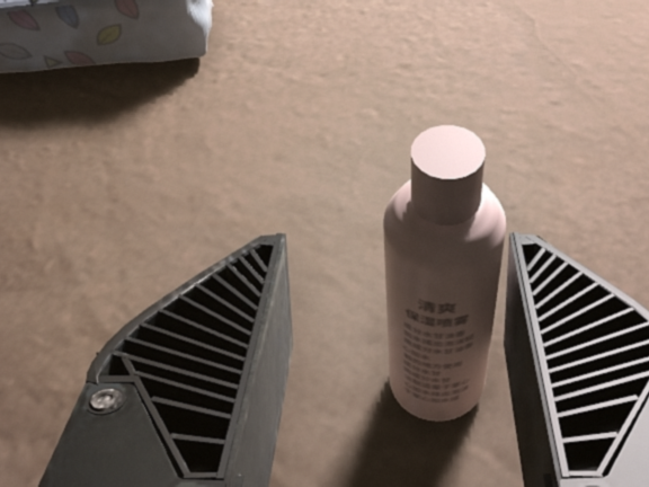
Q1. Width of the small pink bottle please. Measure in cm.
A1. 2.0 cm.

Q2. Estimate the camera's range to the small pink bottle. Measure in cm.
A2. 13.6 cm.

